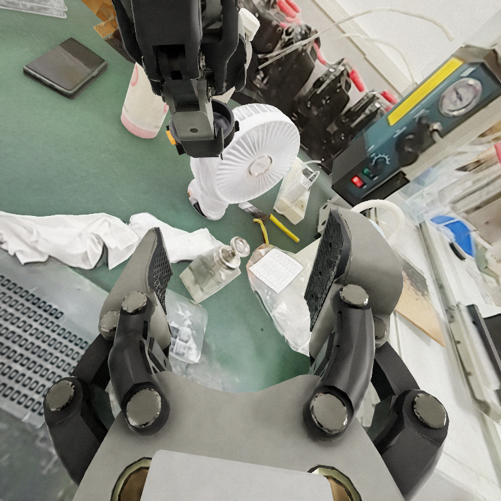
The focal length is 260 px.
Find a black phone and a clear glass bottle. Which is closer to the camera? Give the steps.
Black phone: pixel (62, 69), depth ≈ 44.6 cm
Clear glass bottle: pixel (201, 273), depth ≈ 33.7 cm
Comparison: 33.7 < 44.6
Closer to the camera: clear glass bottle
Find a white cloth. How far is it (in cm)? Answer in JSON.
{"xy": [2, 229], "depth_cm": 27.3}
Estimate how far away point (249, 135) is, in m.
0.33
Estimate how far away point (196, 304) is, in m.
0.37
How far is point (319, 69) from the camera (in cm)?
77.3
